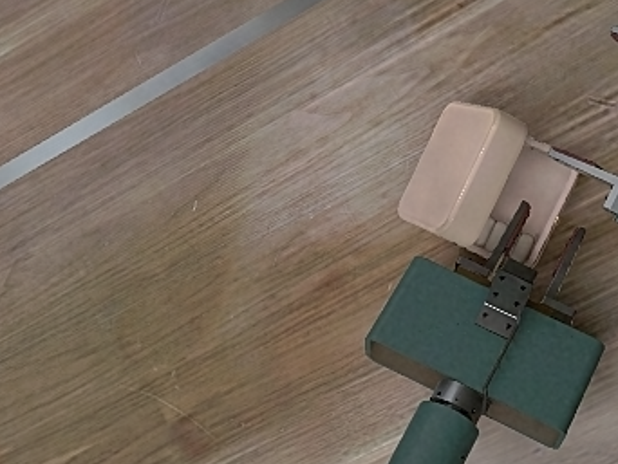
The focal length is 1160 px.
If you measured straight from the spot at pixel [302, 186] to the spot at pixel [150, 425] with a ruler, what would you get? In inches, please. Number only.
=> 9.3
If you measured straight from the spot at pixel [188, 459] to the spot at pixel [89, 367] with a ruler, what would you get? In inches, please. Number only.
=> 4.6
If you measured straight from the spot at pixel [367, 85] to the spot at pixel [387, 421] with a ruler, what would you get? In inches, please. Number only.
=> 10.6
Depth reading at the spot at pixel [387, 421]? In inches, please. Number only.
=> 36.1
